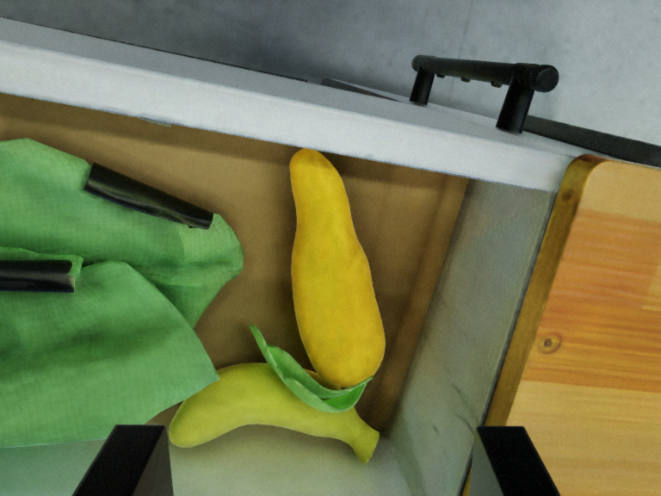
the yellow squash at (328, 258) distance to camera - 227 millimetres.
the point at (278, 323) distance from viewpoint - 273 millimetres.
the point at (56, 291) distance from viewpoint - 220 millimetres.
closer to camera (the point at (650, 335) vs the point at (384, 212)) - The point at (650, 335).
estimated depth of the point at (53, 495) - 224 millimetres.
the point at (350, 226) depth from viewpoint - 229 millimetres.
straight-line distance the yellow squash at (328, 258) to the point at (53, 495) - 137 millimetres.
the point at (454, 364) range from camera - 242 millimetres.
